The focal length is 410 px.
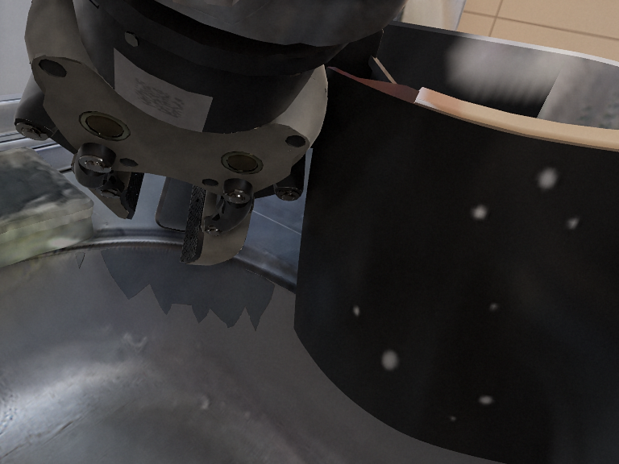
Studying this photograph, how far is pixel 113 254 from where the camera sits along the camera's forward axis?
23.5 cm

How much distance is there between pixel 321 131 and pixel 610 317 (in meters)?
0.10

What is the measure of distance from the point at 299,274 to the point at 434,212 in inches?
3.06

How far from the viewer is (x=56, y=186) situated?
22.7 centimetres

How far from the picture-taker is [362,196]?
0.13 m

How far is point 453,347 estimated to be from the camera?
0.435ft

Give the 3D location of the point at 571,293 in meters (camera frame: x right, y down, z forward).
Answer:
(0.074, 0.017, 0.116)

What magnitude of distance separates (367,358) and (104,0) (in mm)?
133

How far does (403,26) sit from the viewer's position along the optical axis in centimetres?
29.4

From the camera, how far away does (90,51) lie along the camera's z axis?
8.9 centimetres

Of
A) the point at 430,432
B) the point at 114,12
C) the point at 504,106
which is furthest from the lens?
the point at 504,106

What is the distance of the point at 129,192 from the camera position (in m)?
0.18

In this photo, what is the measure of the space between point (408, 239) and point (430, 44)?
0.23 meters

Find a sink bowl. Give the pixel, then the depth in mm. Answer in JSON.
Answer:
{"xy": [234, 288], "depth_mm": 242}

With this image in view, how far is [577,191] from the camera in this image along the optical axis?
0.338 ft

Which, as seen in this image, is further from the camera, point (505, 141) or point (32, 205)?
point (32, 205)

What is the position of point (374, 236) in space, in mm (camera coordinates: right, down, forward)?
(21, 1, 134)
